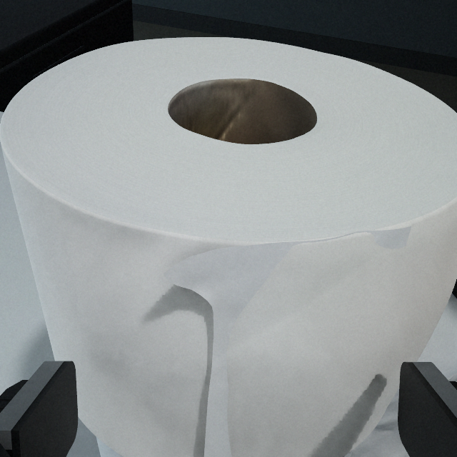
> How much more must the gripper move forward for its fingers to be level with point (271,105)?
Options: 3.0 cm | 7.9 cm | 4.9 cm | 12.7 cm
4.9 cm
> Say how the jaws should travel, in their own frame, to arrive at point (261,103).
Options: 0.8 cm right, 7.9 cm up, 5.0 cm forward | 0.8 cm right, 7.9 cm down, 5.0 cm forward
0.8 cm right, 7.9 cm up, 5.0 cm forward
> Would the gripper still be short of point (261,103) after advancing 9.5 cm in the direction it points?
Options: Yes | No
No
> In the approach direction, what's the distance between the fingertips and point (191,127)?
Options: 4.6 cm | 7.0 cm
4.6 cm
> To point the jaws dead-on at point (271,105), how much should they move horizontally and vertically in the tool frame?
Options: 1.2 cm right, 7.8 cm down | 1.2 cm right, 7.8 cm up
1.2 cm right, 7.8 cm up
